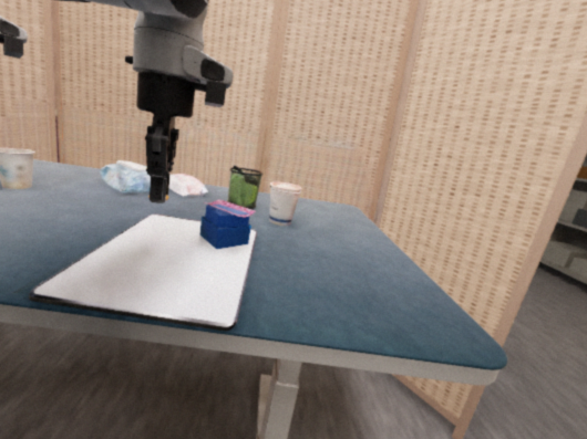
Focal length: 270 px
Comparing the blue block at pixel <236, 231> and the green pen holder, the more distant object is the green pen holder.
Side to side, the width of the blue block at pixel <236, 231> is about 9.0 centimetres.
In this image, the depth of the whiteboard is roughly 39.0 centimetres.
